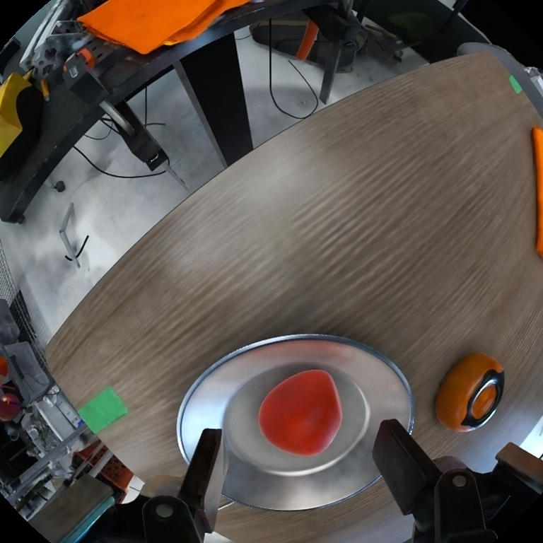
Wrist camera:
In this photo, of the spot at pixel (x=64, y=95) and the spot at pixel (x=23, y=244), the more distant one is the spot at pixel (x=23, y=244).
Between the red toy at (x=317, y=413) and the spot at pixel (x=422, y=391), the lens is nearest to the red toy at (x=317, y=413).
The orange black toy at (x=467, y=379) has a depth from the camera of 4 in.
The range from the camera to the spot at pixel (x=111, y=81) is 5 in.
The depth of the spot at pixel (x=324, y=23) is 7 in.
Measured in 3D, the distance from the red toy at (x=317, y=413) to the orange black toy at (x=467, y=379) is 4 in.
